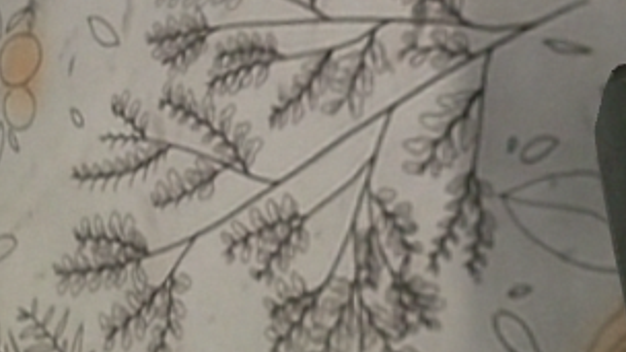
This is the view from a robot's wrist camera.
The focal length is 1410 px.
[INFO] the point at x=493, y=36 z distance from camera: 0.220 meters
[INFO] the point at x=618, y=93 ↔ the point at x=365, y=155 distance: 0.093 meters
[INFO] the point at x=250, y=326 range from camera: 0.246 meters
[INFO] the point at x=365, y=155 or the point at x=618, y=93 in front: the point at x=618, y=93
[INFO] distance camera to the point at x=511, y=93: 0.217 meters
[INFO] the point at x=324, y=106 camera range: 0.239 meters
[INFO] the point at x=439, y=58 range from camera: 0.226 meters
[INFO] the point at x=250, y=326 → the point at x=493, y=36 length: 0.067 meters
